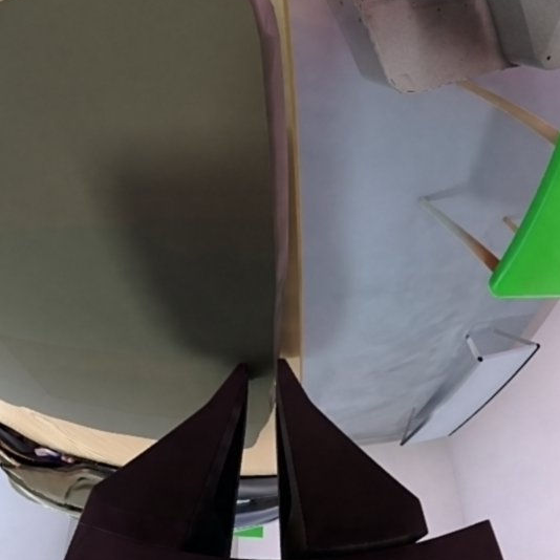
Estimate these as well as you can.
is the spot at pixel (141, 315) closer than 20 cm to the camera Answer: Yes
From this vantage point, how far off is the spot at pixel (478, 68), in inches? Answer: 15.1 in
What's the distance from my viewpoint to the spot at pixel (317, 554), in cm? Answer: 3.2 cm
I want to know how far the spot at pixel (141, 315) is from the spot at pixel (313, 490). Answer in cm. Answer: 7.1 cm
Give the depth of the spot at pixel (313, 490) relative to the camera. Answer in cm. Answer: 4.1 cm
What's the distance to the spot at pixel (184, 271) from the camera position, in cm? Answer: 7.3 cm
